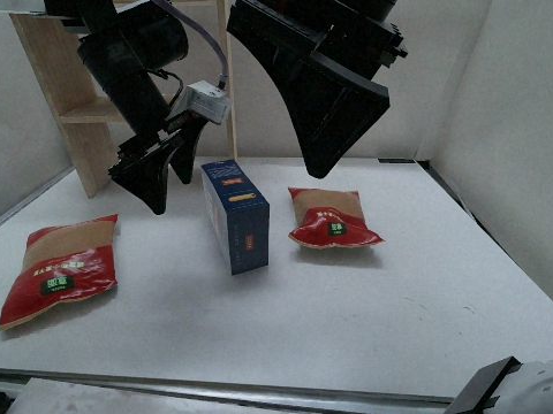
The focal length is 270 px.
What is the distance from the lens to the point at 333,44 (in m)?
0.245

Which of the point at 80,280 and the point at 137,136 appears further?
the point at 80,280

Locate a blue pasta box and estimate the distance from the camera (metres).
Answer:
(239,212), 0.424 metres

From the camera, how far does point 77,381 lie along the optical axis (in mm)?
350

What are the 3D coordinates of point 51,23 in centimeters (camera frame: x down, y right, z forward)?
(-40.2, -49.3, 54.9)

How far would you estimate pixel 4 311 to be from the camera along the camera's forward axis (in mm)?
380

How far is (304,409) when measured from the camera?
353mm

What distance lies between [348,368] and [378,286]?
0.162 m

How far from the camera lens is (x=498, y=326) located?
444mm

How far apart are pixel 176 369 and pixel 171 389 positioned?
2.5 cm

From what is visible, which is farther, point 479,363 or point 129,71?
point 479,363

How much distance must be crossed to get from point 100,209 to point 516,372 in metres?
0.765

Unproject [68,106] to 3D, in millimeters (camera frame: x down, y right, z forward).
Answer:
(-238, -493, 597)

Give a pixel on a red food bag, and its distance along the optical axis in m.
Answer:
[343,209], 0.586 m

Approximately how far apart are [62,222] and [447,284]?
818mm

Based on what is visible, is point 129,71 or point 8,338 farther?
point 8,338

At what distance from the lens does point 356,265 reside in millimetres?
534

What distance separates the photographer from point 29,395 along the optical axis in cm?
31.4

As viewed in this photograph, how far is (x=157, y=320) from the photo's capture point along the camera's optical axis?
1.359ft
